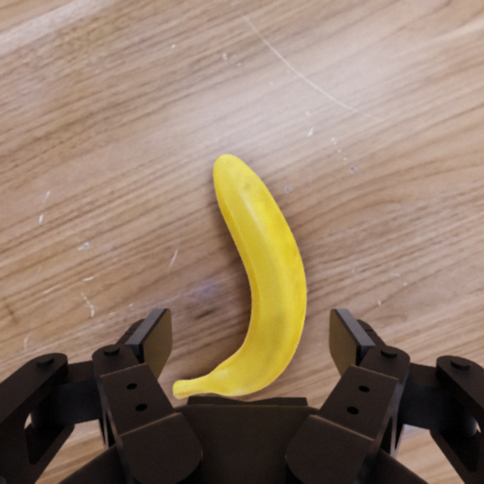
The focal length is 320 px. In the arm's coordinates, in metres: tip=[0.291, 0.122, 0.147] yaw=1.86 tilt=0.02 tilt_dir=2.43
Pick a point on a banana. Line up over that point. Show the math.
Banana: at (260, 229)
Spot straight below the gripper: (249, 278)
Offset right in the picture ~ 0.007 m
Offset up in the picture ~ 0.040 m
Picture right, in the arm's axes = (cos(yaw), sin(yaw)) = (cos(1.86), sin(1.86)) = (-0.285, 0.958)
Picture up, in the arm's axes = (-sin(yaw), cos(yaw)) = (-0.958, -0.285)
Move = offset right * picture right + offset up * picture up = 0.007 * (-0.285, 0.958) + 0.040 * (-0.958, -0.285) = (-0.040, -0.005) m
New position = tip + move = (0.291, 0.122) + (-0.040, -0.005) = (0.251, 0.117) m
Length of the move = sqrt((-0.040)**2 + (-0.005)**2) = 0.040 m
Lined up already (within 0.02 m)? 0.040 >= 0.02, so no
